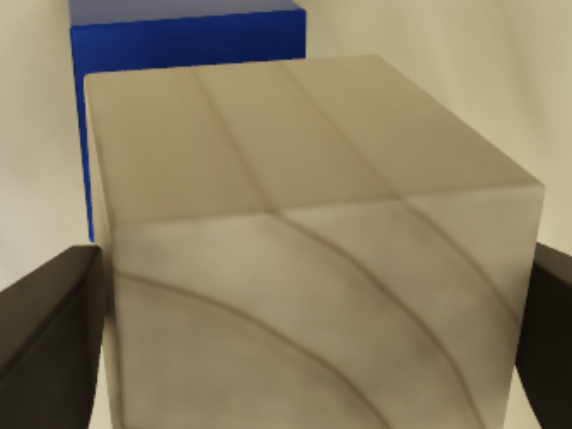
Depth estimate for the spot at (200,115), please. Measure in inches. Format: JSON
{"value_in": 4.4}
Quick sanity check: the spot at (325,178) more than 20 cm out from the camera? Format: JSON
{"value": false}
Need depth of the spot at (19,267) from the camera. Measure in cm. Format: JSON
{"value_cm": 23.7}
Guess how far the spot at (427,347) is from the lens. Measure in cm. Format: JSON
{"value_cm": 10.4}
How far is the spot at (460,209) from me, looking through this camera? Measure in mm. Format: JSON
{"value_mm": 95}
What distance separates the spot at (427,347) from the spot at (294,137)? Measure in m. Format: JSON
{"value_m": 0.031}
